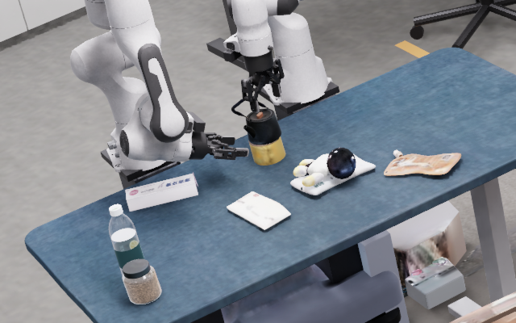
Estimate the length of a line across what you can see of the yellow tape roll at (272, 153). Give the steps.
True span ≈ 8.6 cm
Opposite edges: (252, 153), (284, 149)
Span in pixels = √((284 - 252)² + (153 - 149)²) = 32 px
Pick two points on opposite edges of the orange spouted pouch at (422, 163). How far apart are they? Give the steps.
True span ≈ 18.2 cm
Opposite edges: (388, 165), (456, 163)
Span in pixels = √((456 - 388)² + (165 - 163)²) = 68 px
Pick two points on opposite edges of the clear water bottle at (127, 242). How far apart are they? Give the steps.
True span ≈ 6.2 cm
Opposite edges: (113, 247), (138, 239)
Span in pixels = √((138 - 113)² + (247 - 239)²) = 26 px
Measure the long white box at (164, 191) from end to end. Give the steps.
True span ≈ 19.1 cm
Opposite edges: (126, 201), (197, 183)
Span in pixels = √((197 - 126)² + (201 - 183)²) = 73 px
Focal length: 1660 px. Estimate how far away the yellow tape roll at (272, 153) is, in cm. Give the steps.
Distance = focal length × true span / span in pixels = 1660 × 8.6 / 32 = 446.1 cm
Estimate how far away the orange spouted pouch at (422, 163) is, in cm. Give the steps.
Distance = focal length × true span / span in pixels = 1660 × 18.2 / 68 = 444.3 cm
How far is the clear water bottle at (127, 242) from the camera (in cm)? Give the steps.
Distance = focal length × true span / span in pixels = 1660 × 6.2 / 26 = 395.8 cm
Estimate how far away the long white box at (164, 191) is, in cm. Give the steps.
Distance = focal length × true span / span in pixels = 1660 × 19.1 / 73 = 434.3 cm
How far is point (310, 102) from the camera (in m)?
4.71
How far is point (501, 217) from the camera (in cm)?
461.7
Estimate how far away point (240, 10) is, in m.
4.21
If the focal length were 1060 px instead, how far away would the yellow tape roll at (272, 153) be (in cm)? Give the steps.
Distance = focal length × true span / span in pixels = 1060 × 8.6 / 32 = 284.9 cm
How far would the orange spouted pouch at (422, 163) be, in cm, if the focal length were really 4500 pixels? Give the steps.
Distance = focal length × true span / span in pixels = 4500 × 18.2 / 68 = 1204.4 cm
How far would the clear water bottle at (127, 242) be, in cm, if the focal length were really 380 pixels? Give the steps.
Distance = focal length × true span / span in pixels = 380 × 6.2 / 26 = 90.6 cm
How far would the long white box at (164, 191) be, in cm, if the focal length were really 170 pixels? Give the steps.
Distance = focal length × true span / span in pixels = 170 × 19.1 / 73 = 44.5 cm
